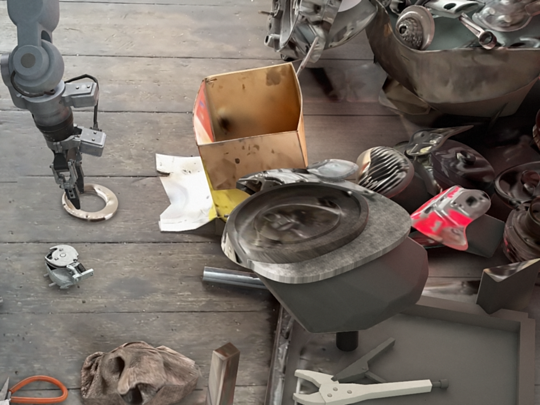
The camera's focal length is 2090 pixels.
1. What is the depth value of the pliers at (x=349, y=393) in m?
Close to 3.54 meters.
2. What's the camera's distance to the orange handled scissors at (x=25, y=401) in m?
Approximately 3.45 meters.
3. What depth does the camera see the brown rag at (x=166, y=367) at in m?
Somewhere near 3.48 meters.
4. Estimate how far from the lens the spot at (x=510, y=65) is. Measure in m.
About 4.02 meters from the camera.
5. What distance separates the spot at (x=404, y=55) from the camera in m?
4.00 meters or so.
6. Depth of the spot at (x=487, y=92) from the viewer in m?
Depth: 4.03 meters.
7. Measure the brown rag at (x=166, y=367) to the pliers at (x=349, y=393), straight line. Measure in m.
That's roughly 0.32 meters.
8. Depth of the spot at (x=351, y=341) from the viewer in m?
3.62 meters, roughly.
